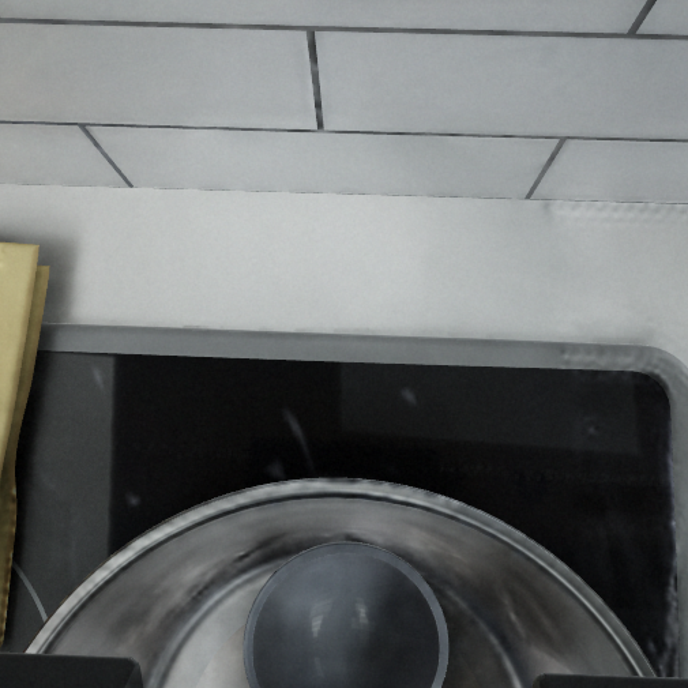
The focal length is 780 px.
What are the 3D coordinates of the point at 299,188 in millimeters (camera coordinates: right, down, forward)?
(-11, -38, 192)

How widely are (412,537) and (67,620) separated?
72 millimetres

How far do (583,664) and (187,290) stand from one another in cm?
12.0

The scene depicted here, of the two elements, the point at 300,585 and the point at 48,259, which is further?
the point at 48,259

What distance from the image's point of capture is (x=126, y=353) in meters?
0.183

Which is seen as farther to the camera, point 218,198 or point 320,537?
point 218,198

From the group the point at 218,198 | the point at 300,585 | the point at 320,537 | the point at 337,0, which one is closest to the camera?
the point at 337,0

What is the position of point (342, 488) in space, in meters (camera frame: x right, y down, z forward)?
(0.000, 0.024, 0.131)

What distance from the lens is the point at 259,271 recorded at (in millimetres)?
191

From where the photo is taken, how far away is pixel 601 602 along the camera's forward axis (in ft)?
0.419

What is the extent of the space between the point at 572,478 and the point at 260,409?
0.241 feet

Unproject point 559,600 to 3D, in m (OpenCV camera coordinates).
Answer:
(0.039, 0.046, 0.139)

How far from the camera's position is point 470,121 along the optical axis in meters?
0.152

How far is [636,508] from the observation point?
0.580ft

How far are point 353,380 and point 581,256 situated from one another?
64 mm

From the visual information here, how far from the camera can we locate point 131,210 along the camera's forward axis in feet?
0.635

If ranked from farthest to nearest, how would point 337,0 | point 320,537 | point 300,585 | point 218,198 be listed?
point 218,198, point 320,537, point 300,585, point 337,0

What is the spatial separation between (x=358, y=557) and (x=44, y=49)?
106 millimetres

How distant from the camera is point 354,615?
0.507ft

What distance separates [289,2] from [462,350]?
0.304ft

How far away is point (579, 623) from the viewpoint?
138 millimetres

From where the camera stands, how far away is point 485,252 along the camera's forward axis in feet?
0.626
